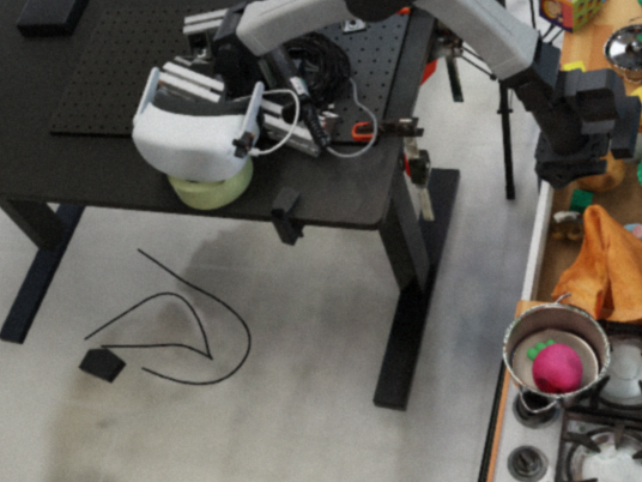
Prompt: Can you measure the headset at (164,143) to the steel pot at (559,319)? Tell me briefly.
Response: roughly 2.0 feet

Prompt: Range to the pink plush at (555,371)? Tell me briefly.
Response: Roughly 3.9 feet from the viewpoint.

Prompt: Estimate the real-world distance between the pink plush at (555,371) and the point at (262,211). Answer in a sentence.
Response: They're about 1.6 feet apart.

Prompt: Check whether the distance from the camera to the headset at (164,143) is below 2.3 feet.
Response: No

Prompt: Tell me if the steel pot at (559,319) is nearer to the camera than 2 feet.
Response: No

